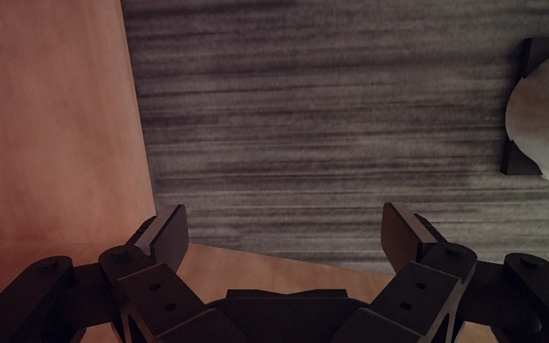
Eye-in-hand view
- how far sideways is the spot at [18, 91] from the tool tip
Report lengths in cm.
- left 32.8 centimetres
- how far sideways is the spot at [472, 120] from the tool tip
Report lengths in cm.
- right 25.1 centimetres
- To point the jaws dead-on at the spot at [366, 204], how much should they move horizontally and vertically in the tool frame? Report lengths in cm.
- right 12.4 centimetres, then down 12.8 centimetres
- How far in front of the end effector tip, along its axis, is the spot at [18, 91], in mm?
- approx. 287 millimetres
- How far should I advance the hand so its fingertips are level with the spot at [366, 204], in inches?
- approx. 12.5 inches
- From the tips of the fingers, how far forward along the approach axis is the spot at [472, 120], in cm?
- approx. 31.0 centimetres
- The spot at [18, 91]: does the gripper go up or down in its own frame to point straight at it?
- up
